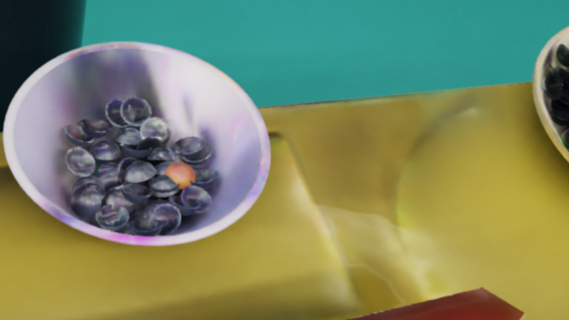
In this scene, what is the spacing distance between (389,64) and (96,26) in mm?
470

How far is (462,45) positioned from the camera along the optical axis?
6.213ft

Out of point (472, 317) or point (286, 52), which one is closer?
point (472, 317)

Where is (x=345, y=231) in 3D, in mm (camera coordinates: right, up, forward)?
(32, -37, 586)

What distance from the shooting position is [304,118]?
0.634 metres

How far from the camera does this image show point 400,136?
641mm

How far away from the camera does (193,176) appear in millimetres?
559

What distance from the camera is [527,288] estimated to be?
587mm

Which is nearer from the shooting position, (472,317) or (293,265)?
(472,317)

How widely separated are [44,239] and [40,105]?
65mm

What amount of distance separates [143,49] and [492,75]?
1.349m

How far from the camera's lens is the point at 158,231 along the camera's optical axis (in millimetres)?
533

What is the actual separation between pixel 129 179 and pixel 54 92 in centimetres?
5.7

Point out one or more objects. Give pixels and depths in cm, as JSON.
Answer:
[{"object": "grey round shell", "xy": [107, 222], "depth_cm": 54.2}]

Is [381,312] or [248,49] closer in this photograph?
[381,312]

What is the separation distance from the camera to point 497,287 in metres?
0.583

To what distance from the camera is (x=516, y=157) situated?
65.0 centimetres

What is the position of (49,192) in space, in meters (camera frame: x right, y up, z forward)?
(-0.111, -0.015, 0.530)
